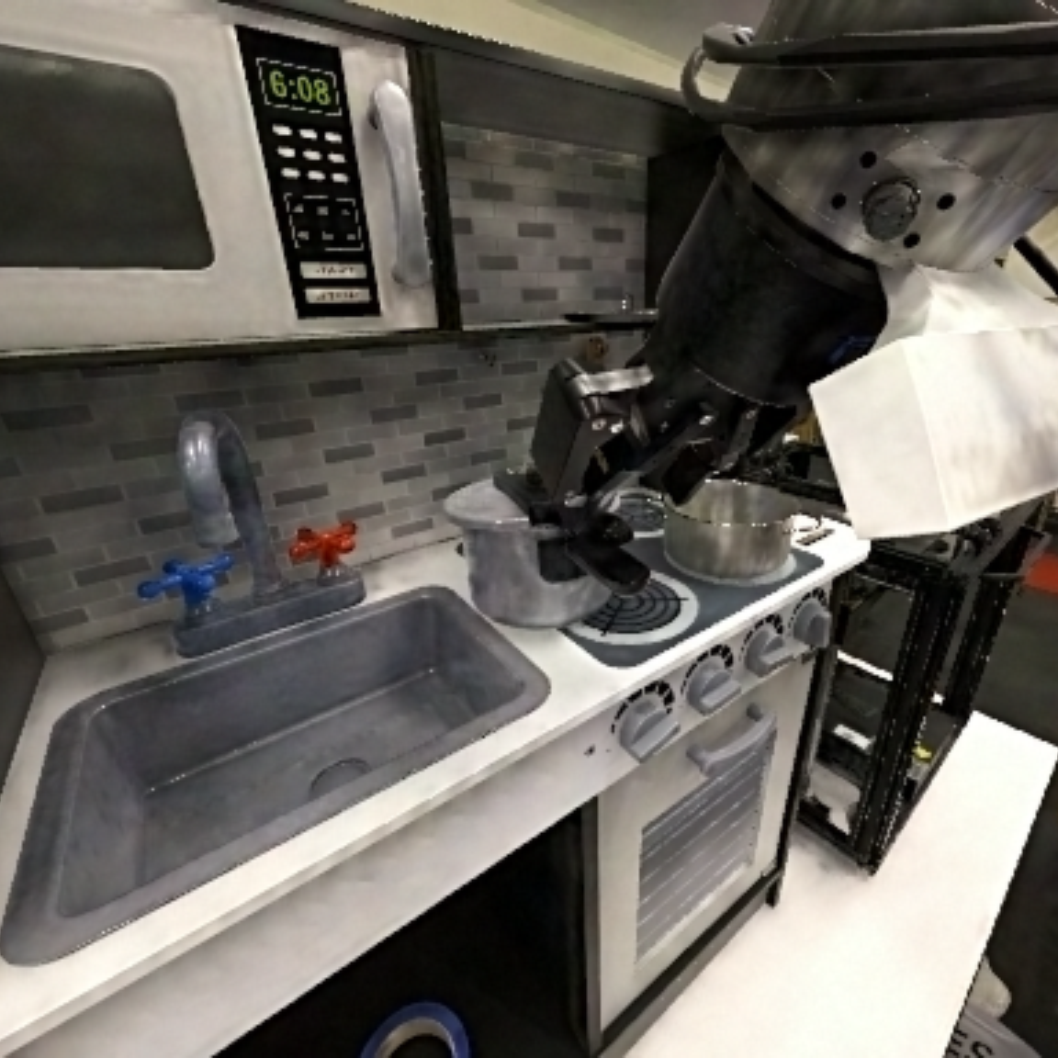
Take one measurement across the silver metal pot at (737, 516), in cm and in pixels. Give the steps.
Actual size ≈ 12.2 cm
Opposite edges: (664, 529), (812, 529)
Size in pixels = 812 - 664 = 148 px
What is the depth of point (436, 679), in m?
0.446
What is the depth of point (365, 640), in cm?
41.5
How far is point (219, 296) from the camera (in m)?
0.277
